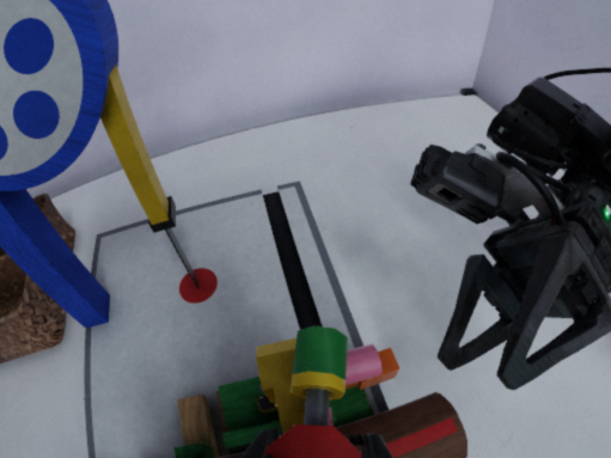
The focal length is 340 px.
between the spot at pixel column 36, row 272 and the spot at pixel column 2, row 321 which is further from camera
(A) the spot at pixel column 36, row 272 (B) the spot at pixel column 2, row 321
(B)
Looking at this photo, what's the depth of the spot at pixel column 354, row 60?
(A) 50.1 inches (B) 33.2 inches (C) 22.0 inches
(C)
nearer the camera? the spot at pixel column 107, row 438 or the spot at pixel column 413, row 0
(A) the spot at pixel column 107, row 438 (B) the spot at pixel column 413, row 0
(A)
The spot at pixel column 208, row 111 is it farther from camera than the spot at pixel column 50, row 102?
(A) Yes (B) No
(A)
